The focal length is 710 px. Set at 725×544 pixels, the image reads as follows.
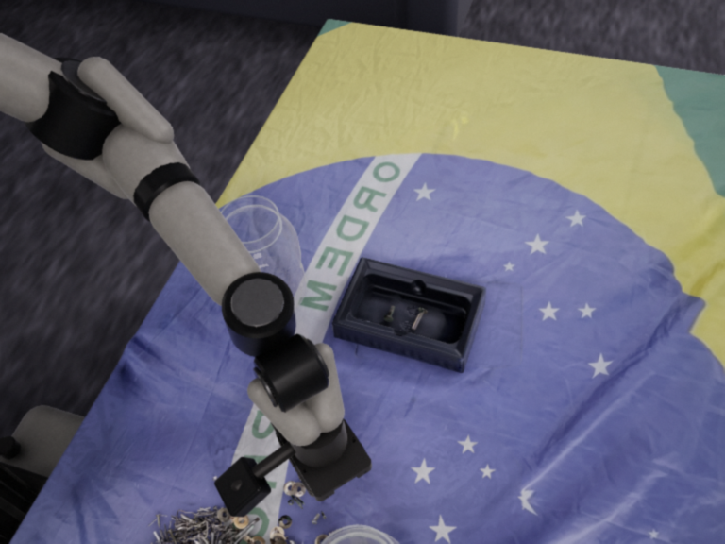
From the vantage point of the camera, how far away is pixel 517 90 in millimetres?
1185

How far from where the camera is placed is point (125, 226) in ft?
6.736

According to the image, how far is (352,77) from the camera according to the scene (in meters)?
1.231

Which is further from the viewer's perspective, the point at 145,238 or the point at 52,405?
the point at 145,238

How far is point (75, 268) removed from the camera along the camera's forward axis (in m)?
1.974

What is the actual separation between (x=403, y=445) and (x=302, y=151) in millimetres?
514

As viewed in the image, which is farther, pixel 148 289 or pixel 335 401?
pixel 148 289

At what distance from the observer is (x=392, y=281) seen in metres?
0.948

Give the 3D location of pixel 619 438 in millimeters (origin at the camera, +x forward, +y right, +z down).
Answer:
(823, 297, 192)

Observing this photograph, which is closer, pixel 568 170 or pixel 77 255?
pixel 568 170

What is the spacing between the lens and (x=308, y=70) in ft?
4.103

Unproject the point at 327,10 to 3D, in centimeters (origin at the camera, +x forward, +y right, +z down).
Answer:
(244.7, -12.1, -89.6)

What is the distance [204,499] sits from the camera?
0.814 metres

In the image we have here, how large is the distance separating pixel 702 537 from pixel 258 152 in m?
0.805

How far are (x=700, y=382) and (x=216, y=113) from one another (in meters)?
1.817

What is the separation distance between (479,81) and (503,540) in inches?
29.59

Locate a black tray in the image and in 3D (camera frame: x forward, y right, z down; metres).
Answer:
[362, 321], at (0.908, -0.001, 0.063)

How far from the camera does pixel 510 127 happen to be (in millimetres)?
1135
